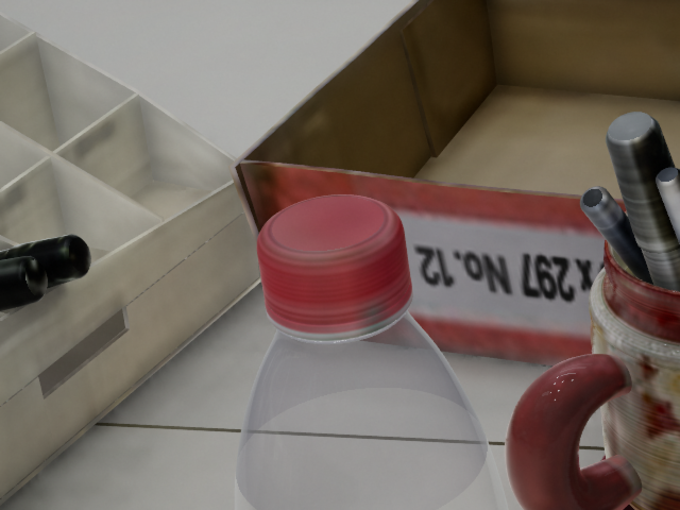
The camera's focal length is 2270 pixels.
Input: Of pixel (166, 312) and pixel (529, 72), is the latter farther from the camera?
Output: Yes.
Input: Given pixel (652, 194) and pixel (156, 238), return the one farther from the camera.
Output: pixel (156, 238)
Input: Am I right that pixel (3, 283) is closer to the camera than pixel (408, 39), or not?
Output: Yes.
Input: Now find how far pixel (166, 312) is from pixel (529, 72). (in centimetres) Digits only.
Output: 25.6
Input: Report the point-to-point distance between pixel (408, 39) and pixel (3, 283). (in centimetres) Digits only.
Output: 26.0
